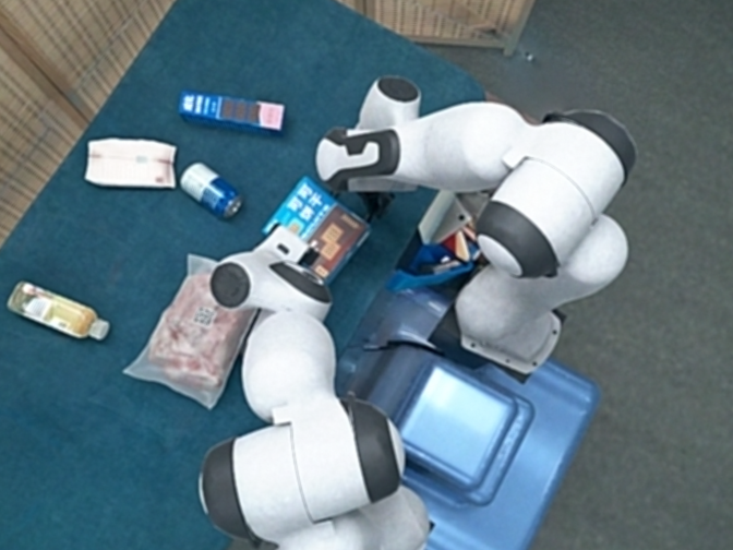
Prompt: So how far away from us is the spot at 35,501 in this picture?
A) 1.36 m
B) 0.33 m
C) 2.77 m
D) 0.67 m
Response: A)

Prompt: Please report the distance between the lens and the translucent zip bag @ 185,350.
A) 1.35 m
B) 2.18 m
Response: A)

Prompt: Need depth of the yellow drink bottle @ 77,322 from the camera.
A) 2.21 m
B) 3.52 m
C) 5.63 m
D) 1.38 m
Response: D)

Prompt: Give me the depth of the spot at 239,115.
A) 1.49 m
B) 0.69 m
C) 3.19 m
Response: A)

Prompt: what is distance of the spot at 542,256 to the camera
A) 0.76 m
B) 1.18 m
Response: A)

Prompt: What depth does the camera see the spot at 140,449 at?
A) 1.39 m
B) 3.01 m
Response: A)

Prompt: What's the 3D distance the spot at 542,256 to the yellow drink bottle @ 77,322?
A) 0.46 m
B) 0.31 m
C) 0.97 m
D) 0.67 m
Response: C)

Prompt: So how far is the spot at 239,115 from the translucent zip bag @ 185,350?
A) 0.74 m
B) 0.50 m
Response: B)

